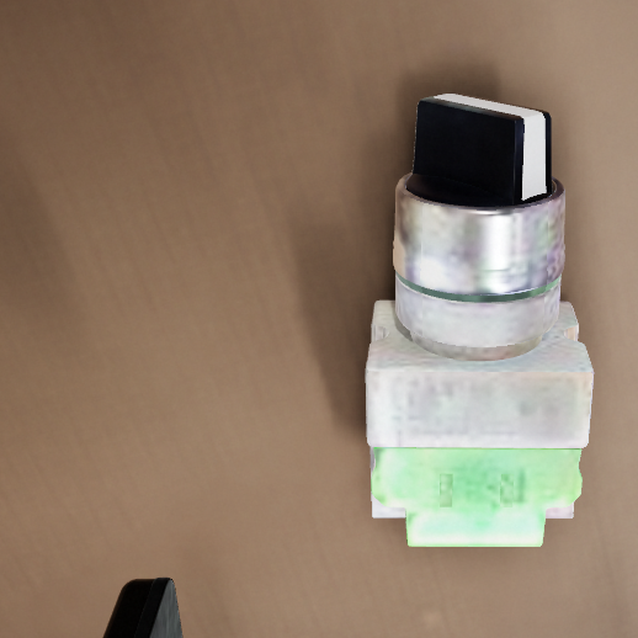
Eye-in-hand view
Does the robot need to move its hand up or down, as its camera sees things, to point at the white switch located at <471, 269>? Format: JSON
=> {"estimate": "up"}
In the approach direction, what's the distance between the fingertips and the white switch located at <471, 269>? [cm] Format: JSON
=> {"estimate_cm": 2.5}
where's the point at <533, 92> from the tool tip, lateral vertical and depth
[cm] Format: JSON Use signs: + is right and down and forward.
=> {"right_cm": 1.3, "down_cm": -6.0, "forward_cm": 5.4}
